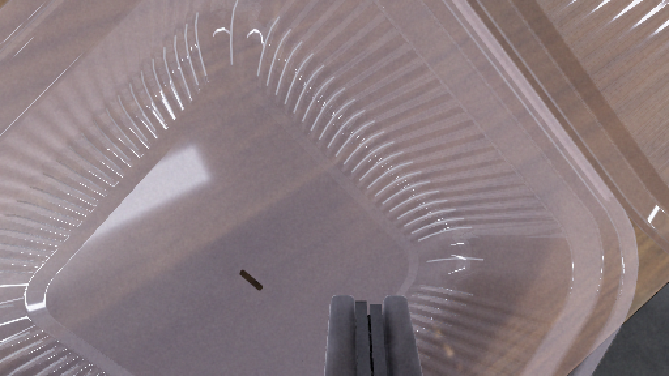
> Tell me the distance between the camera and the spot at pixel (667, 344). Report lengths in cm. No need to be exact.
95 centimeters
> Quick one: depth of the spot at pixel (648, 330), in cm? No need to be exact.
96 centimeters
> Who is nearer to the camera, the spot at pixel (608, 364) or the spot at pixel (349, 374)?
the spot at pixel (349, 374)
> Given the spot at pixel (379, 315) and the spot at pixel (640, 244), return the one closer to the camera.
the spot at pixel (379, 315)
